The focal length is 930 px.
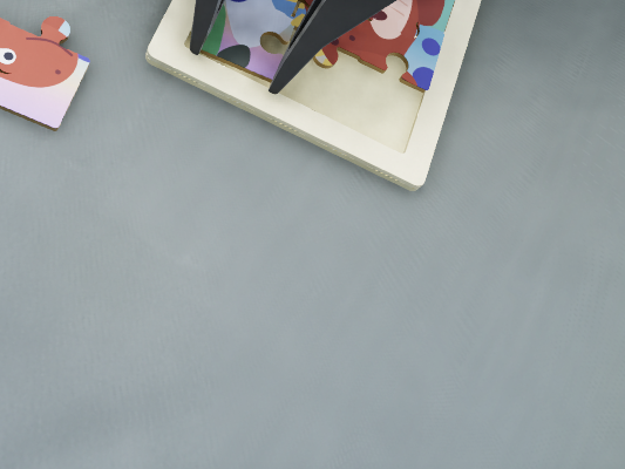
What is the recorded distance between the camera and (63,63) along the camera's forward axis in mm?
312

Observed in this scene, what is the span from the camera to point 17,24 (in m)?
0.315

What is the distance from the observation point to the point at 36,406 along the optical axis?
272 mm

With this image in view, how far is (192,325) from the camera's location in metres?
0.297

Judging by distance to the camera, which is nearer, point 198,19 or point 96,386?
point 96,386

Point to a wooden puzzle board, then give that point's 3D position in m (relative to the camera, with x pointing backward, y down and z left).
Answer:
(373, 138), at (-0.343, -0.035, -0.023)

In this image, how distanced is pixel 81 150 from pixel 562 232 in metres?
0.184

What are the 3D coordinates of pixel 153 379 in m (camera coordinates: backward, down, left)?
(-0.287, 0.045, 0.049)

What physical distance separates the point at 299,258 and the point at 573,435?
116 mm

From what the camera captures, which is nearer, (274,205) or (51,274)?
(51,274)

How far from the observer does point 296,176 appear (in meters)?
0.330

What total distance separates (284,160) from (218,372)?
0.082m

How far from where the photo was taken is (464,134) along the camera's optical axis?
1.189 feet

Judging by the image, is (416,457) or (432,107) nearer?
(416,457)

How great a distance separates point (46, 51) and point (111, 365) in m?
0.109

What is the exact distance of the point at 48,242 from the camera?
0.291m

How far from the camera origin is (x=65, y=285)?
11.34 inches

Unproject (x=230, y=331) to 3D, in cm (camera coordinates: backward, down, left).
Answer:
(-30.1, 3.1, 2.7)
